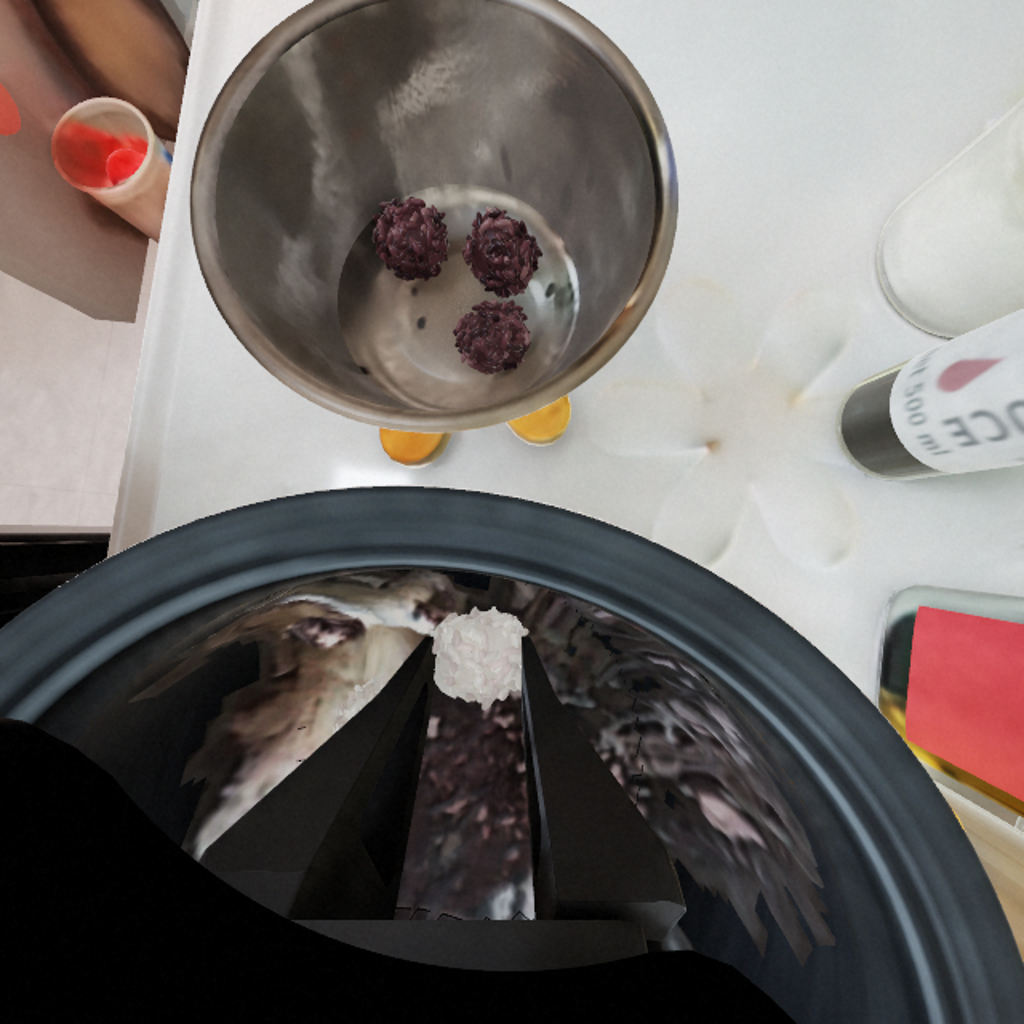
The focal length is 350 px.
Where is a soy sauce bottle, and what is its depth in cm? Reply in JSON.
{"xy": [957, 423], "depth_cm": 14.9}
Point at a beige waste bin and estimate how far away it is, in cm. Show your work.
Pixel: (111, 148)
Edges: (97, 199), (149, 123)
Apparent size = √((149 − 97)² + (199 − 123)²) = 92 px
Real size ≈ 21.9 cm
Distance from the camera = focal length × real size ÷ apparent size = 350 × 21.9 ÷ 92 = 83.3 cm
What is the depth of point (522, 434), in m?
0.193
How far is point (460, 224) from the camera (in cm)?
19.4
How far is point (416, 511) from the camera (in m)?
0.067
